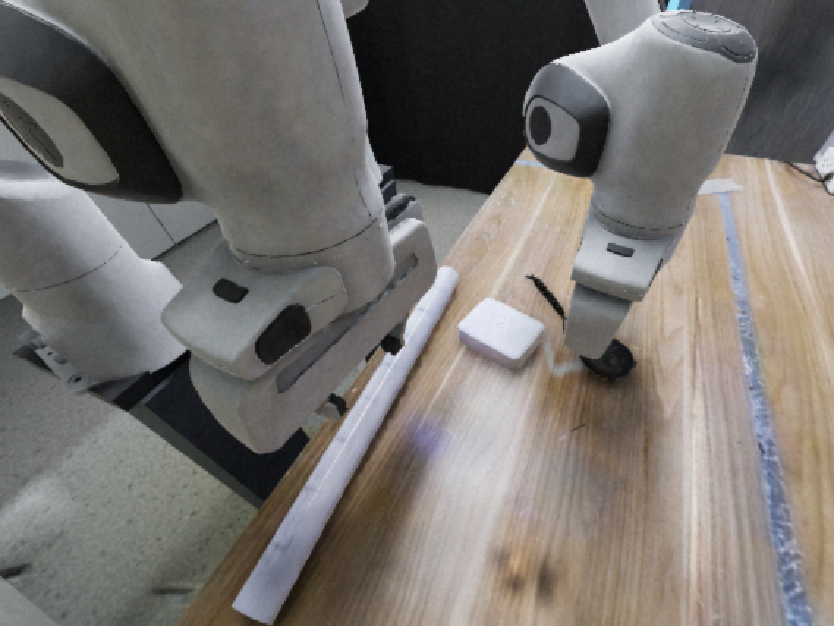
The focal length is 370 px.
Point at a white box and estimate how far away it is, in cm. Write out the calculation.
Position in the image: (502, 329)
Opposite edges: (469, 313), (533, 351)
Apparent size = √((533 - 469)² + (351 - 313)²) = 74 px
Actual size ≈ 10.1 cm
Distance = focal length · actual size / apparent size = 370 · 10.1 / 74 = 50.5 cm
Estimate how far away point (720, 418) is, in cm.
42.7
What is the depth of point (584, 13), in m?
1.718
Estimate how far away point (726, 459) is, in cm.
39.4
